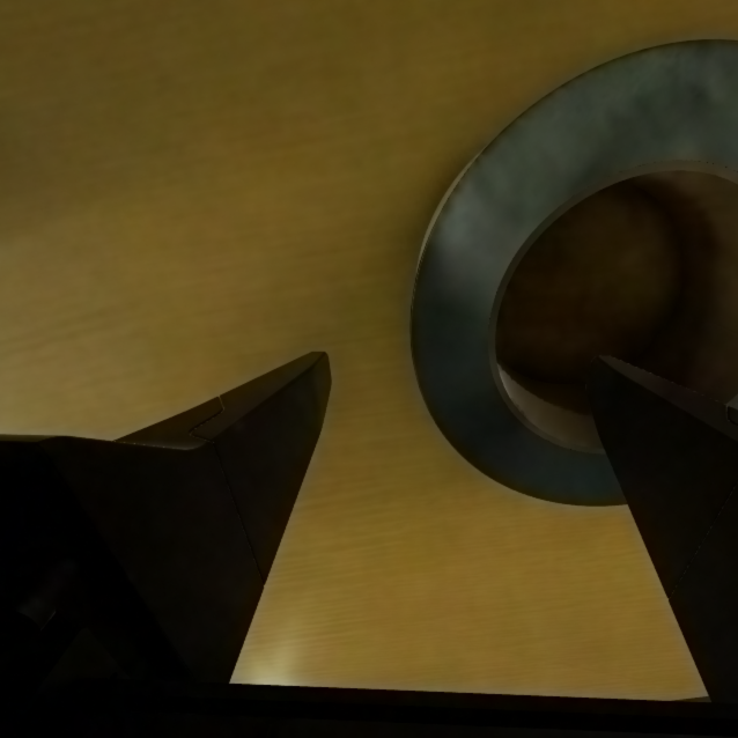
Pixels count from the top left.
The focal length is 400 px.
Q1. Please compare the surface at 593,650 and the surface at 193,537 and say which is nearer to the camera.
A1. The surface at 193,537.

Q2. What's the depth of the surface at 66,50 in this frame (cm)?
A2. 14.8 centimetres.

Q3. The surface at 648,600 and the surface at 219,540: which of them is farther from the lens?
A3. The surface at 648,600.

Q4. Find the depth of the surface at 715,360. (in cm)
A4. 11.4 centimetres.

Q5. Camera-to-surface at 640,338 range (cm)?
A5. 14.8 centimetres.

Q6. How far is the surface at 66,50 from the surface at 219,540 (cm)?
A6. 16.4 centimetres.

